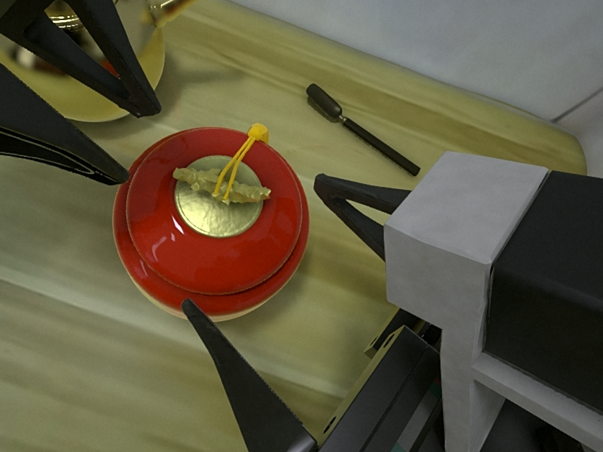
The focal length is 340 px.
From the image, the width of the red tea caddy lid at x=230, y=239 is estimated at 9.9 cm.
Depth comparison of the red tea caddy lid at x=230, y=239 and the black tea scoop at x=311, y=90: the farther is the black tea scoop.
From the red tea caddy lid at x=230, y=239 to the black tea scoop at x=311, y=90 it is 23.6 cm.
